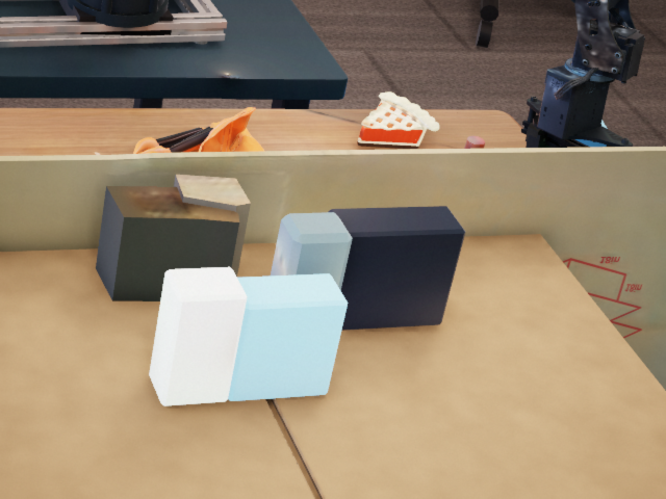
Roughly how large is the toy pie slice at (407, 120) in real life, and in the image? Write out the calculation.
Real size ≈ 6.2 cm
Edges: (365, 118), (438, 122)
Size in pixels = √((438 − 365)² + (122 − 118)²) = 73 px
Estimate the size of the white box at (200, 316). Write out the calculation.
Real size ≈ 7.7 cm
Edges: (187, 404), (208, 268)
Size in pixels = √((208 − 187)² + (404 − 268)²) = 138 px
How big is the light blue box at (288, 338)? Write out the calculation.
Real size ≈ 7.0 cm
Edges: (284, 397), (293, 275)
Size in pixels = √((293 − 284)² + (397 − 275)²) = 122 px
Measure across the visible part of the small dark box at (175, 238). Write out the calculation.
Real size ≈ 8.6 cm
Edges: (99, 238), (244, 238)
Size in pixels = 244 − 99 = 145 px
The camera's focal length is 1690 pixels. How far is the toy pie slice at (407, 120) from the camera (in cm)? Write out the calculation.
Distance = focal length × real size / size in pixels = 1690 × 6.2 / 73 = 143.5 cm
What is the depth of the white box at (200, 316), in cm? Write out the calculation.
Distance = focal length × real size / size in pixels = 1690 × 7.7 / 138 = 94.3 cm
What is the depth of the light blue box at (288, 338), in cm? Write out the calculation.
Distance = focal length × real size / size in pixels = 1690 × 7.0 / 122 = 97.0 cm
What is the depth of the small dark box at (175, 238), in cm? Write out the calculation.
Distance = focal length × real size / size in pixels = 1690 × 8.6 / 145 = 100.2 cm
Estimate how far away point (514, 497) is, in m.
0.909
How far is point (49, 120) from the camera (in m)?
1.367
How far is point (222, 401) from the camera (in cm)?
93.2
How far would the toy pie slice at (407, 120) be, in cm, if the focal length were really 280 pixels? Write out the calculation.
Distance = focal length × real size / size in pixels = 280 × 6.2 / 73 = 23.8 cm
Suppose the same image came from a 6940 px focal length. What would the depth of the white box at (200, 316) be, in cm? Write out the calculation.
Distance = focal length × real size / size in pixels = 6940 × 7.7 / 138 = 387.2 cm
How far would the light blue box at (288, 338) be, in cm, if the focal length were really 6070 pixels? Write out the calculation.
Distance = focal length × real size / size in pixels = 6070 × 7.0 / 122 = 348.3 cm
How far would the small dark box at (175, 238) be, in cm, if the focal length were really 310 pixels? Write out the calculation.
Distance = focal length × real size / size in pixels = 310 × 8.6 / 145 = 18.4 cm
